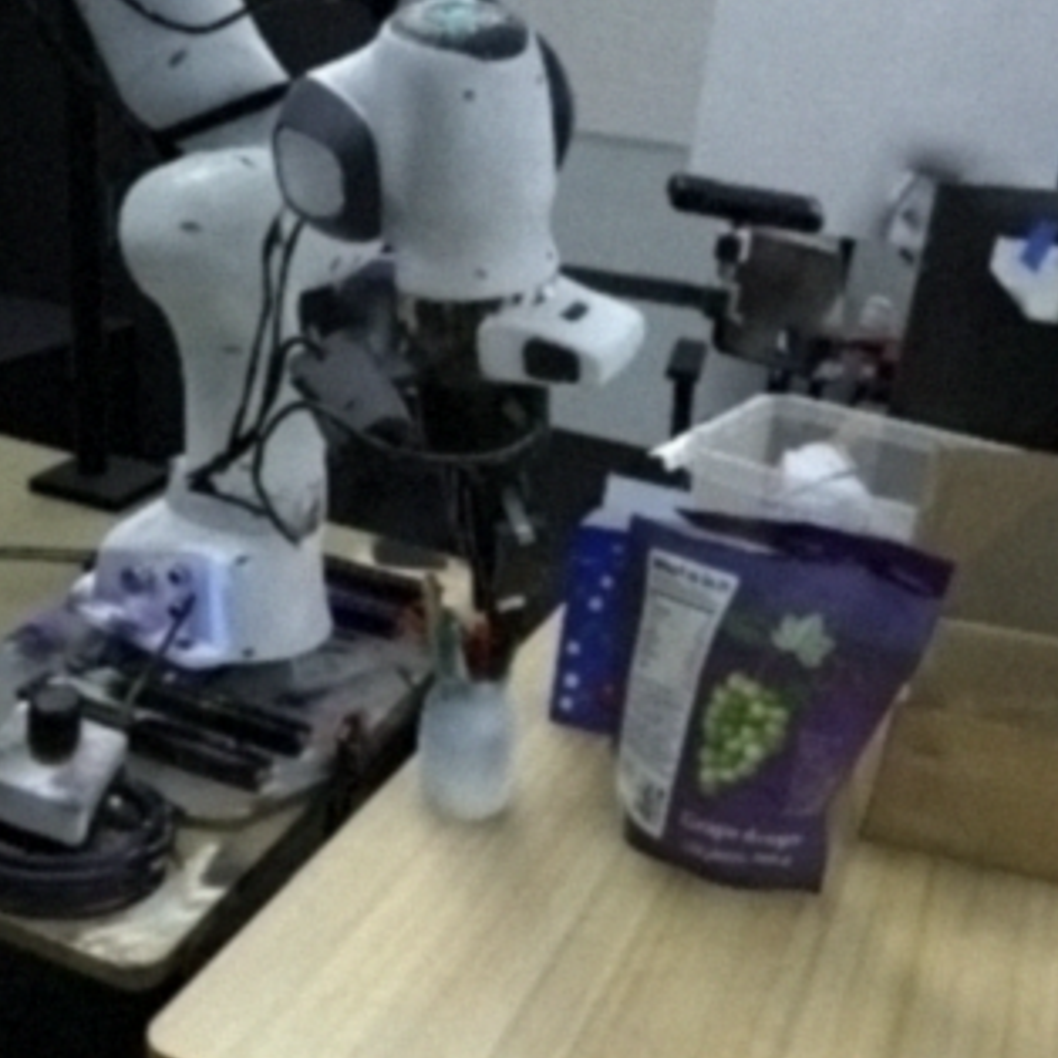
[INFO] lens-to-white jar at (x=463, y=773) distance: 85.4 centimeters
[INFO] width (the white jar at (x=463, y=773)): 6.3 centimeters
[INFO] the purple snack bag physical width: 16.7 centimeters
